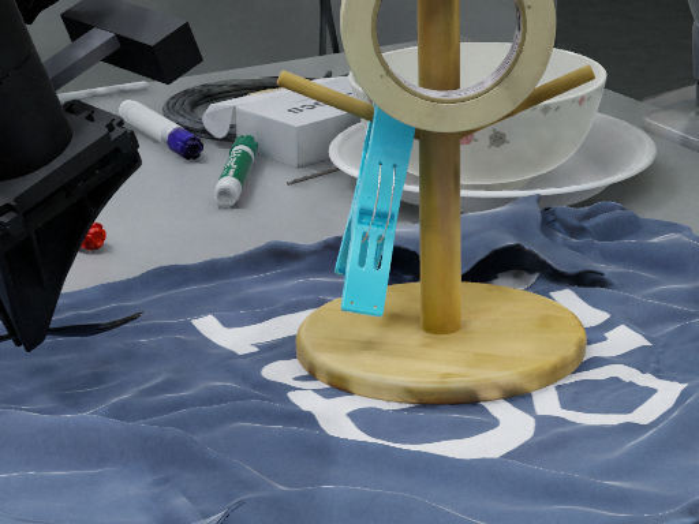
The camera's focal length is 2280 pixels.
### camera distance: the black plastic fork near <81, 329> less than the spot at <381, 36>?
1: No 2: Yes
2: Yes

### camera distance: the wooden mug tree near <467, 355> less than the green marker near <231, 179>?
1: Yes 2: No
1: Yes

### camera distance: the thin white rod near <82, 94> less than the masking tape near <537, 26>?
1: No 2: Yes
1: No

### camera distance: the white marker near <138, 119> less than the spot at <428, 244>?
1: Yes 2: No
2: No

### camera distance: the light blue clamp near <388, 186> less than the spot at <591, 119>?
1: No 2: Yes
2: Yes

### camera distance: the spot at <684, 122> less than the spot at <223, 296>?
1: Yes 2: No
2: No

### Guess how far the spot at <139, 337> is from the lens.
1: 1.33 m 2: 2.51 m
1: 1.33 m

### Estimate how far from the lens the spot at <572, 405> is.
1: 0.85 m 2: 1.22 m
2: 1.22 m

